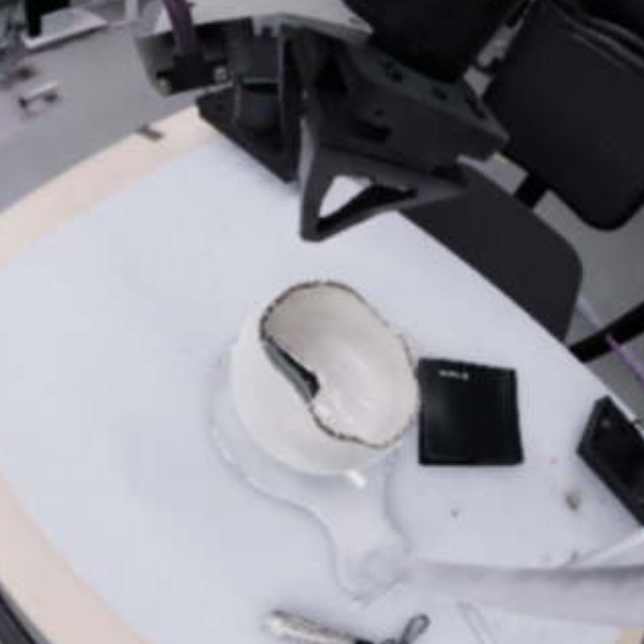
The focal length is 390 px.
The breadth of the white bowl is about 123 millimeters.
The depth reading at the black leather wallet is 328 millimeters.
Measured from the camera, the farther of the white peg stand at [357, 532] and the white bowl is the white bowl.
